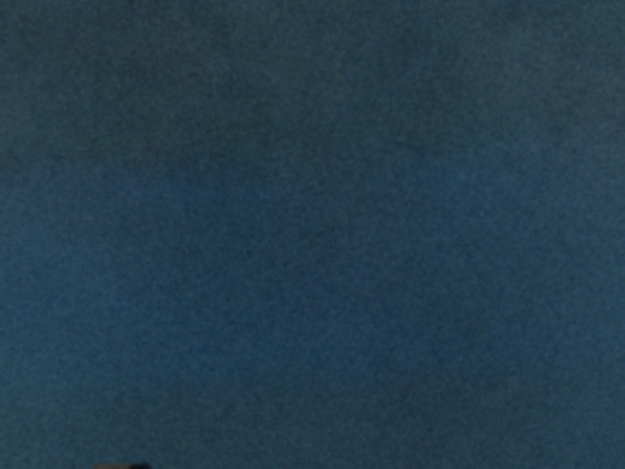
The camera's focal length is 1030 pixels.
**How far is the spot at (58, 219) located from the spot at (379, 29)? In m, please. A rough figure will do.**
approx. 0.13 metres

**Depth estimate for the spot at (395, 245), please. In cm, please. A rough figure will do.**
approx. 35 centimetres

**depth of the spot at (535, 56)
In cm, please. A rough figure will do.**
approx. 33 centimetres

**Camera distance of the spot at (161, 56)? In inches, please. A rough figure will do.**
approx. 14 inches

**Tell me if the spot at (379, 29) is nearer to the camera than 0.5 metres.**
yep

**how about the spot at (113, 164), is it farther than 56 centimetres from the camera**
nope

